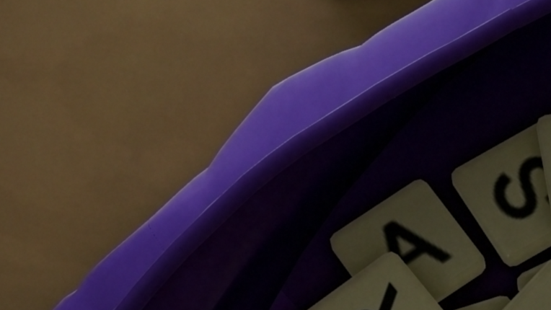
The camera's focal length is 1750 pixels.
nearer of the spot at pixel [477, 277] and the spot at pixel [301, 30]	The spot at pixel [477, 277]
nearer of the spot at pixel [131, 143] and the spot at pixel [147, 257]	The spot at pixel [147, 257]
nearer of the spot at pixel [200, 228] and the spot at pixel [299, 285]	The spot at pixel [200, 228]
